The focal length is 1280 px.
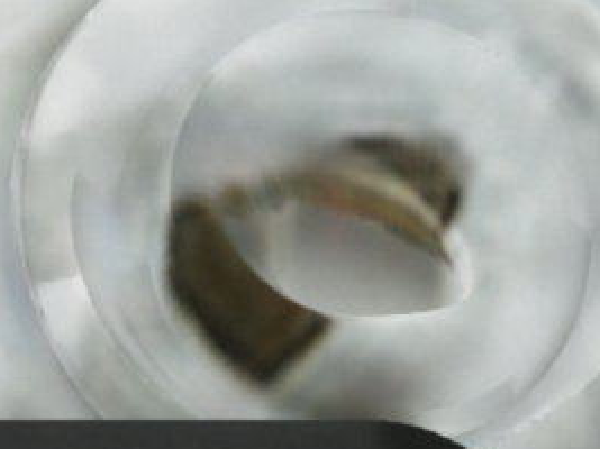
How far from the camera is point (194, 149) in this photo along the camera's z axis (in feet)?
0.37

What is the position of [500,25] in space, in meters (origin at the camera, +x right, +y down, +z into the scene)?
(0.019, -0.019, 0.121)

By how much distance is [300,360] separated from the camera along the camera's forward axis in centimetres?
10.4

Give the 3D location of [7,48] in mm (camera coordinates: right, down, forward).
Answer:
(-27, -16, 118)

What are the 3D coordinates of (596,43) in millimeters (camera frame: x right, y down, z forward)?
(27, -17, 115)

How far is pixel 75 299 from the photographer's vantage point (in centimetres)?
10.5

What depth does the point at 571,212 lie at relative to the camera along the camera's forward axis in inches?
4.36

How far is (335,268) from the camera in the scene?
14.0cm

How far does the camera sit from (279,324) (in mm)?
105

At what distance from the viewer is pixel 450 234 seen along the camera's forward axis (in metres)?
0.12

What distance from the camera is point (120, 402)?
102mm

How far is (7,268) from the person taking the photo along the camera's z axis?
0.362ft
